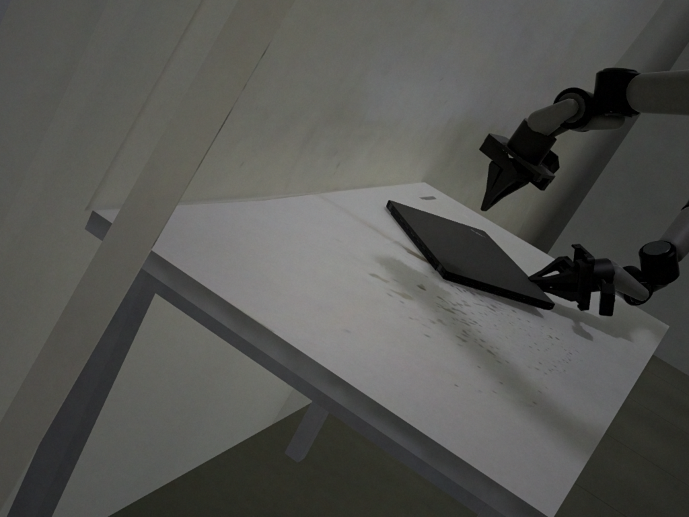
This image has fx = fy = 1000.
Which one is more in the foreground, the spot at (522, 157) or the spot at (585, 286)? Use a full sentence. Of the spot at (585, 286) and the spot at (522, 157), the one nearer the lens is the spot at (522, 157).
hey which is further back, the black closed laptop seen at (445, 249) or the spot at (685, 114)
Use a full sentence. Of the black closed laptop seen at (445, 249) and the spot at (685, 114), the camera is farther from the black closed laptop seen at (445, 249).
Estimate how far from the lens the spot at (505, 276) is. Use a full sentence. The image puts the spot at (505, 276) at a depth of 1.67 m.
